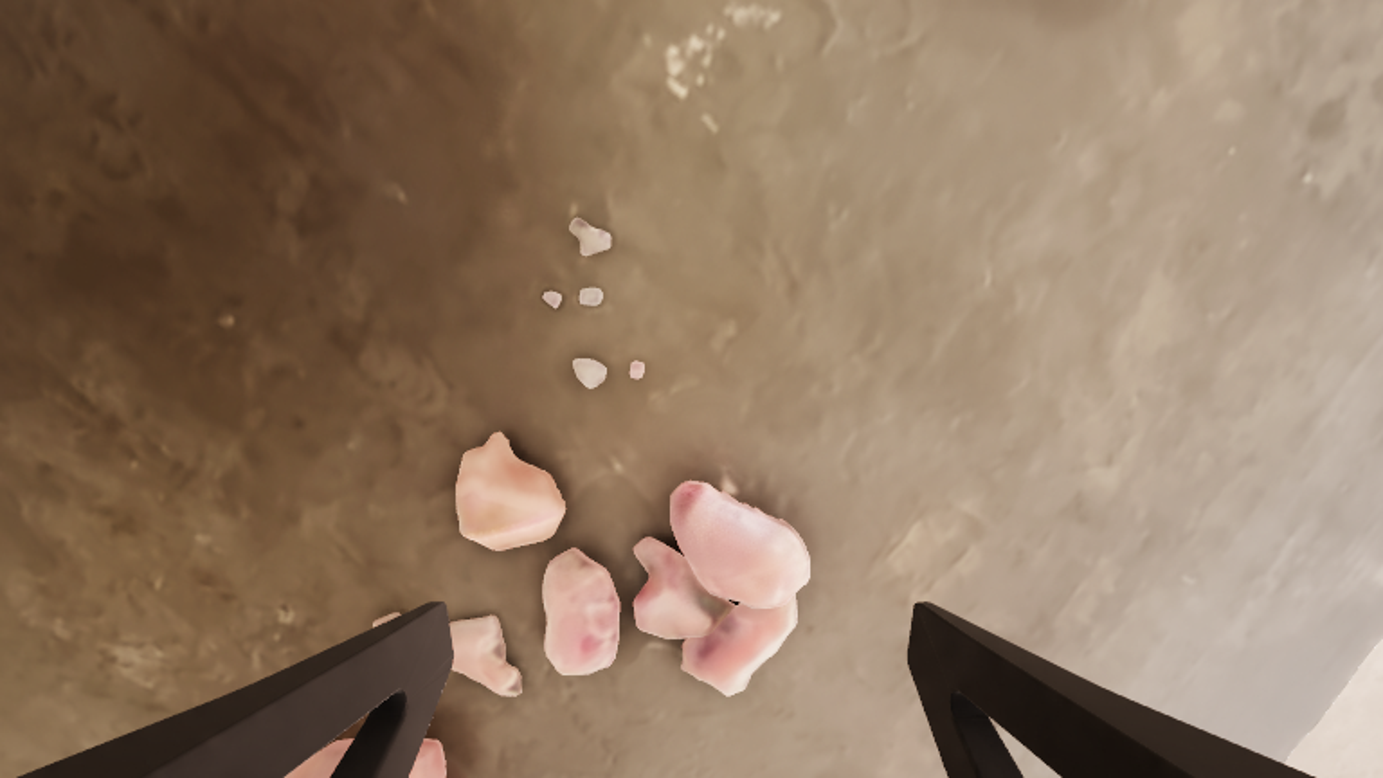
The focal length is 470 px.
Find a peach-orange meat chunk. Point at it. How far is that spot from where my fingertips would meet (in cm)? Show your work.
Where the fingertips would meet: at (680, 628), depth ≈ 9.1 cm
Peach-orange meat chunk: at (508, 508), depth ≈ 18.2 cm
Ahead = object depth - fingertip depth = 18.2 - 9.1 = 9.1 cm
Right of the fingertips ≈ -6.9 cm
Down from the fingertips ≈ 0.0 cm
Straight-line distance = sqrt(ahead^2 + right^2 + down^2) = sqrt(9.1^2 + (-6.9)^2 + 0.0^2) = 11.4 cm
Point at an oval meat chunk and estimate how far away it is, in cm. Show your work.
Location: (580, 600)
Edge pixels: (580, 551), (580, 675)
Size in pixels = 675 - 551 = 124 px
Physical size ≈ 5.1 cm
Distance = focal length * physical size / size in pixels = 470 * 5.1 / 124 = 19.3 cm
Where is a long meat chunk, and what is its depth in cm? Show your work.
Location: (755, 544)
Edge pixels: (712, 594), (753, 507)
Size in pixels = sqrt((753 - 712)^2 + (594 - 507)^2) = 96 px
Physical size ≈ 3.6 cm
Distance = focal length * physical size / size in pixels = 470 * 3.6 / 96 = 17.6 cm
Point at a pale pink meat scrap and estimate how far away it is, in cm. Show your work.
Location: (470, 647)
Edge pixels: (479, 617), (488, 687)
Size in pixels = sqrt((488 - 479)^2 + (687 - 617)^2) = 71 px
Physical size ≈ 3.3 cm
Distance = focal length * physical size / size in pixels = 470 * 3.3 / 71 = 21.8 cm
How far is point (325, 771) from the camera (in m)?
0.176
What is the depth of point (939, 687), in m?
0.080
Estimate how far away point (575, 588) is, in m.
0.187
